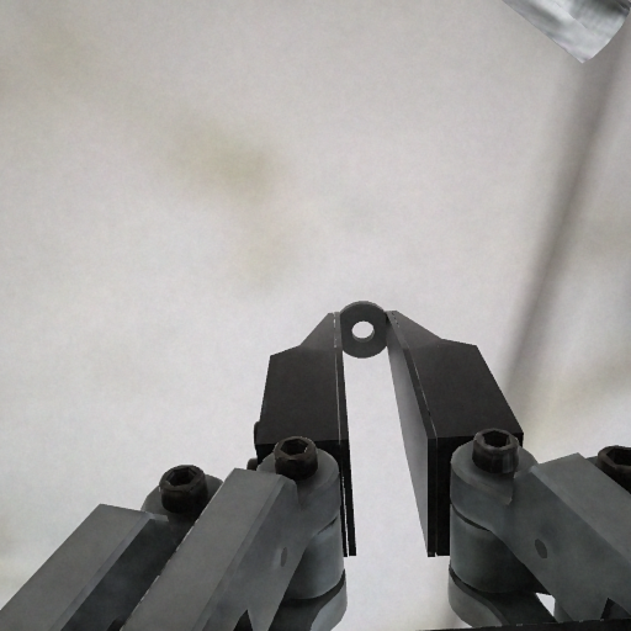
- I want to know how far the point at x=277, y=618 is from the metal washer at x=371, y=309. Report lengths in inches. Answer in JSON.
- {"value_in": 2.9}
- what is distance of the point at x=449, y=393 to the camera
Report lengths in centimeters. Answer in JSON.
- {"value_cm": 8.8}
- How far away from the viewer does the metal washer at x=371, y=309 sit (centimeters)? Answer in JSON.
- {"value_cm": 13.4}
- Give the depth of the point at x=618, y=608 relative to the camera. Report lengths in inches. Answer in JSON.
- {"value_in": 2.1}
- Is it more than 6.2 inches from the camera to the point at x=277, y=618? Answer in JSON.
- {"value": false}
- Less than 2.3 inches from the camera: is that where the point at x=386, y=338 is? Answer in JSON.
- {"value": false}
